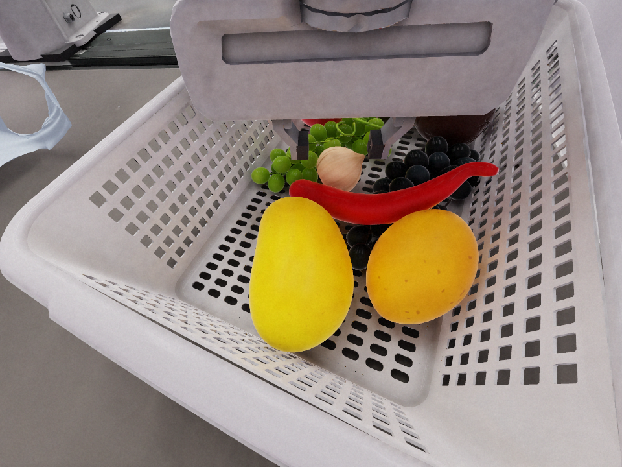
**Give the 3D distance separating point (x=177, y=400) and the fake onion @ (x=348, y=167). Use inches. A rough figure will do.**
8 inches

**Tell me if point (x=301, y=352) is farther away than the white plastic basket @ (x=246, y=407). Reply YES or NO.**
YES

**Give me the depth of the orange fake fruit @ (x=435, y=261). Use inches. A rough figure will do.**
The orange fake fruit @ (x=435, y=261) sits about 6 inches away.

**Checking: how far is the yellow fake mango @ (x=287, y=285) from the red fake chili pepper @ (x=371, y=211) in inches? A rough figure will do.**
Best guess: 3 inches.

